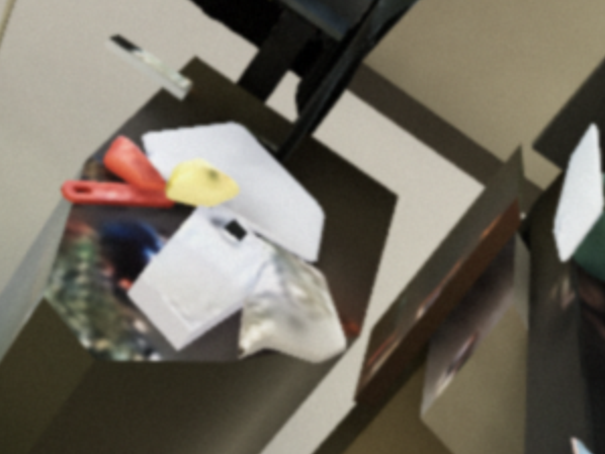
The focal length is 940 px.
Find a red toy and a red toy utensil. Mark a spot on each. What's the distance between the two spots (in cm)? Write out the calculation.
Red toy: at (128, 157), depth ~ 98.4 cm
Red toy utensil: at (136, 195), depth ~ 97.8 cm
Difference in the image plane ~ 4.1 cm
Depth difference = 98.4 - 97.8 = 0.6 cm
Total distance = sqrt(difference in the image plane**2 + depth difference**2) = sqrt(4.1**2 + 0.6**2) = 4.1 cm
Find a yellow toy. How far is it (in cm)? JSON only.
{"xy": [185, 177], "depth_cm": 97.5}
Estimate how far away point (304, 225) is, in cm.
109.2
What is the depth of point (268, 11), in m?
2.038
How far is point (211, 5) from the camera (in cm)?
203.5
